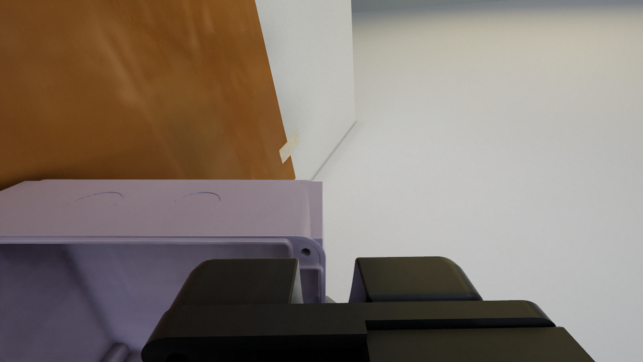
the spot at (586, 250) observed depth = 29 cm
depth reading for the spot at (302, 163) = 41 cm
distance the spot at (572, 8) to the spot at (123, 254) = 187 cm
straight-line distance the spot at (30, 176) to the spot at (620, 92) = 90 cm
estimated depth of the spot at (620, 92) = 55 cm
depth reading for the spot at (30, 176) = 14 cm
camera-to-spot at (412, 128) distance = 53 cm
